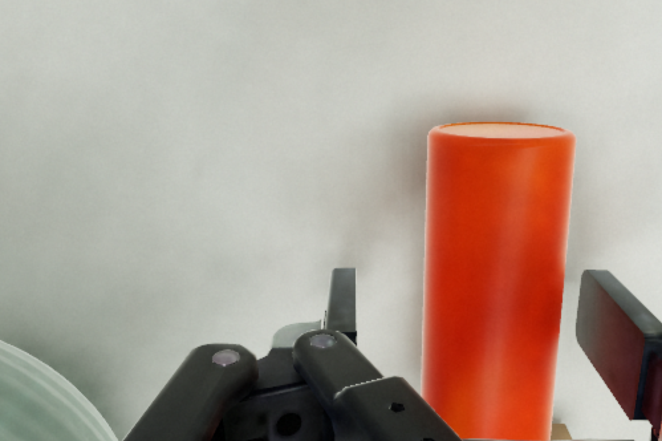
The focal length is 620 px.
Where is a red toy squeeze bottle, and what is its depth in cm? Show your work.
Position in the image: (500, 288)
Edge pixels: (423, 277), (563, 283)
Apparent size = √((563 - 423)² + (283 - 277)²) = 140 px
Actual size ≈ 3.4 cm
Distance from the camera = focal length × actual size / apparent size = 620 × 3.4 / 140 = 15.1 cm
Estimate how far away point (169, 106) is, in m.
0.173
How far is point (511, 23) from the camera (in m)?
0.163
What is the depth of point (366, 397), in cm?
9.7
